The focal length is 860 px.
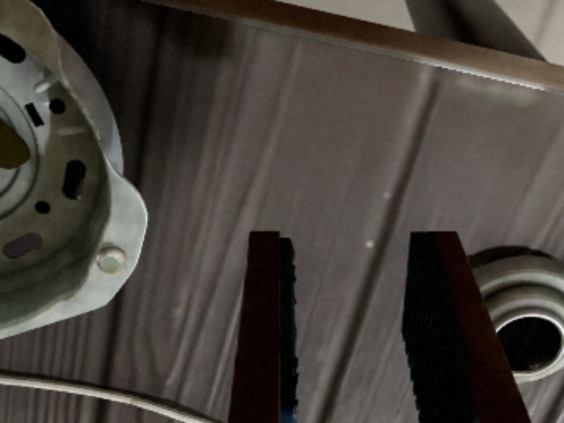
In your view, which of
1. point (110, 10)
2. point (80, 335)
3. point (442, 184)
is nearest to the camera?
point (110, 10)

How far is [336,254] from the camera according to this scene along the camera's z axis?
0.775ft

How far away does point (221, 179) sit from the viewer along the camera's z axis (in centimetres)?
22.5

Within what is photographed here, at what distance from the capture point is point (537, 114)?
21.6cm

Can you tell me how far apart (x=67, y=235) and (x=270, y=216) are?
0.174ft

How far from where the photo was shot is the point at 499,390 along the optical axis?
0.13m

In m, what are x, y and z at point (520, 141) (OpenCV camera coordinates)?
(0.060, -0.018, 0.220)

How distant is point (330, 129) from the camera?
0.715ft

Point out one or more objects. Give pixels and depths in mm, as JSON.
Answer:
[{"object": "thin white wire", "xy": [11, 381], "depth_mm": 254}, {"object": "silver stepped ring", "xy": [514, 287], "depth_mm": 231}]

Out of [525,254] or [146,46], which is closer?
[146,46]

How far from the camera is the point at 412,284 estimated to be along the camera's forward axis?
163mm

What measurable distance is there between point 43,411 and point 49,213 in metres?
0.08

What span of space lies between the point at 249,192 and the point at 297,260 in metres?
0.03

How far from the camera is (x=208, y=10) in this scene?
204mm

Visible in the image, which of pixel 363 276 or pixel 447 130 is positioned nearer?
pixel 447 130

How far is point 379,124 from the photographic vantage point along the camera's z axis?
217mm

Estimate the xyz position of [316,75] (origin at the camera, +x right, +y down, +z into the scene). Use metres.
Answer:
(0.008, -0.033, 0.211)
